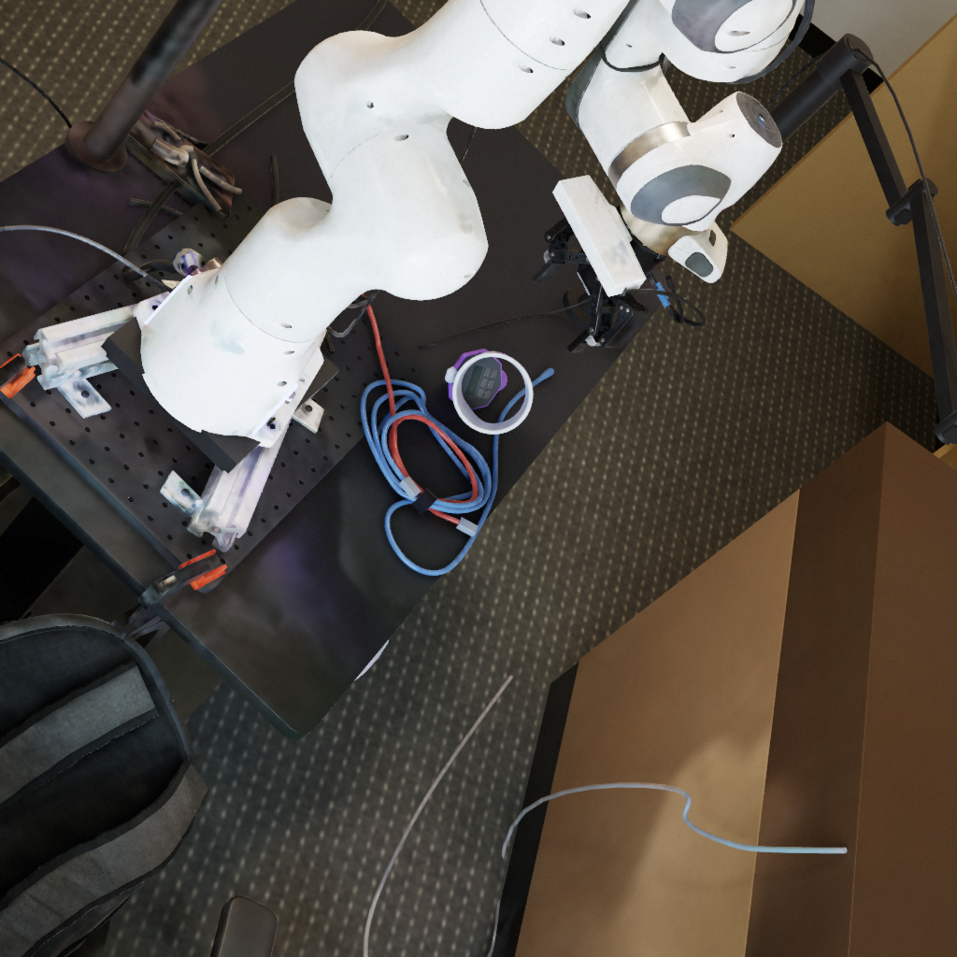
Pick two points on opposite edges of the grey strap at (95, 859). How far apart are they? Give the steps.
Actual size ~ 5.7 cm
Opposite edges: (83, 842), (120, 893)
Apparent size = sqrt((120 - 83)**2 + (893 - 842)**2) = 63 px
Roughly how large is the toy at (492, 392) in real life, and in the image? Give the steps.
Actual size ~ 10.5 cm
Opposite edges: (458, 358), (521, 422)
Apparent size = sqrt((521 - 458)**2 + (422 - 358)**2) = 90 px
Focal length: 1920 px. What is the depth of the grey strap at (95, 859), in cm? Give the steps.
Distance = focal length * actual size / apparent size = 1920 * 5.7 / 63 = 173.7 cm
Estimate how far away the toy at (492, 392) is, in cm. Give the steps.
Distance = focal length * actual size / apparent size = 1920 * 10.5 / 90 = 224.0 cm
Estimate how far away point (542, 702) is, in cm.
298.5
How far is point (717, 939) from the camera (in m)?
2.17
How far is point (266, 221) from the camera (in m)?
1.70
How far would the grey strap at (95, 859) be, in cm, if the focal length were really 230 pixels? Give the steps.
Distance = focal length * actual size / apparent size = 230 * 5.7 / 63 = 20.8 cm
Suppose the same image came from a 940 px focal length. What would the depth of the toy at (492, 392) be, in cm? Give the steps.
Distance = focal length * actual size / apparent size = 940 * 10.5 / 90 = 109.7 cm
